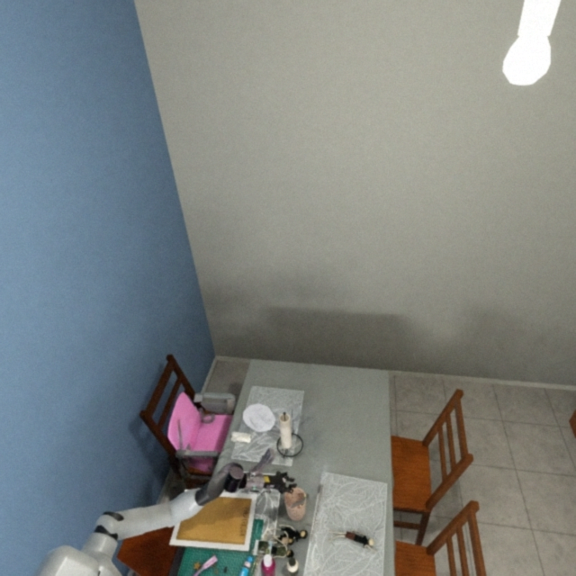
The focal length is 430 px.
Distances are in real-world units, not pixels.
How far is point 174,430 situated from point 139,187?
4.337 ft

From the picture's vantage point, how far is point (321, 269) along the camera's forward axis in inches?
115.93

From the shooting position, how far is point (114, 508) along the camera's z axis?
220.9cm

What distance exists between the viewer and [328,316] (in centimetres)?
319.4

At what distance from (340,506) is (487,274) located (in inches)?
67.96

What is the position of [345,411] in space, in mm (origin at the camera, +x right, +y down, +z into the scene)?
(304, 658, 2271)

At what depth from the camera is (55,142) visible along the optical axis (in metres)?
1.645

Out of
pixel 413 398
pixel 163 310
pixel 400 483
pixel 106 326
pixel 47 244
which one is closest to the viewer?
pixel 47 244

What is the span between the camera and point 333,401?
2.326m

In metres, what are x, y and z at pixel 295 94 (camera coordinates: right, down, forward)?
(0.041, -1.030, 2.280)

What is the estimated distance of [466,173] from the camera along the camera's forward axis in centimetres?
238.6

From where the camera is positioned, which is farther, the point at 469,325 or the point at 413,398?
the point at 413,398

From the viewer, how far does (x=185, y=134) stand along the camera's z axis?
8.244 ft

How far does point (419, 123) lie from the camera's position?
7.439 ft

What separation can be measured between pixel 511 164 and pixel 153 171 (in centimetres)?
197.8

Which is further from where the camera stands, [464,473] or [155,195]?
[464,473]

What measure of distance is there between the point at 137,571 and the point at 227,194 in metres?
2.076
